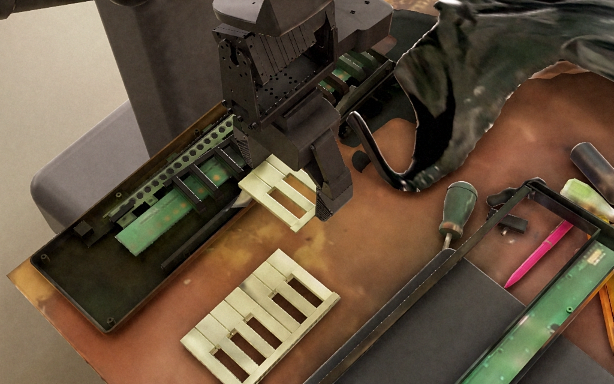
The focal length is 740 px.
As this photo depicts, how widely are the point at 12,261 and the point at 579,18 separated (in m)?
1.321

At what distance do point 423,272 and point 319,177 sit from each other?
0.519 ft

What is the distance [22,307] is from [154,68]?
2.689 ft

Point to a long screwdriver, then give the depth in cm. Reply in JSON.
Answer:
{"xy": [584, 155], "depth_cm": 82.2}

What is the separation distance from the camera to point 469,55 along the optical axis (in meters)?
0.852

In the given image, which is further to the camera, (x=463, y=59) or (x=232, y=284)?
(x=463, y=59)

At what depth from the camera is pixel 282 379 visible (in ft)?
2.351

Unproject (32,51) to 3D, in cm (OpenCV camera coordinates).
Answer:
(-75.3, -38.5, 202.7)

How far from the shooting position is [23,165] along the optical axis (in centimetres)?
181.3

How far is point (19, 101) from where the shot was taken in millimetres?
1929

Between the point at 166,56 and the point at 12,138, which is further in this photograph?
the point at 12,138

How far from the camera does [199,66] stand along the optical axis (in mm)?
1070

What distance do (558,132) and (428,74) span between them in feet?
0.562

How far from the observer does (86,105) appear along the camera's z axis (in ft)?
6.280

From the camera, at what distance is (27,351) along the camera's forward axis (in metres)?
1.543

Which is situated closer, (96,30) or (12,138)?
(12,138)

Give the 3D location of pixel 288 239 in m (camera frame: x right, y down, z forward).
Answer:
(-0.020, 0.052, 0.803)

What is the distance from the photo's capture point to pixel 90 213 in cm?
81.8
